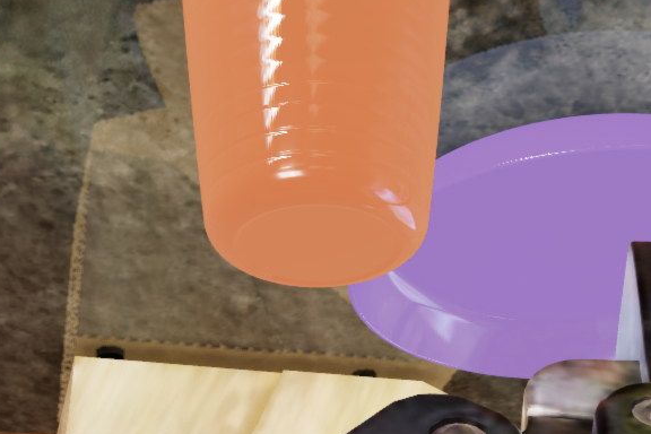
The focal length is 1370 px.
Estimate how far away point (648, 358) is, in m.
0.139
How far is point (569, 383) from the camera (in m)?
0.138
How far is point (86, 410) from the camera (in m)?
0.573
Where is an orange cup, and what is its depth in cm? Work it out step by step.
Location: (267, 6)
Opposite edges: (189, 92), (441, 92)
Span in pixels = 441 - 189 = 252 px
Actual span ~ 6.6 cm
Depth = focal length * actual span / span in pixels = 1370 * 6.6 / 252 = 35.9 cm
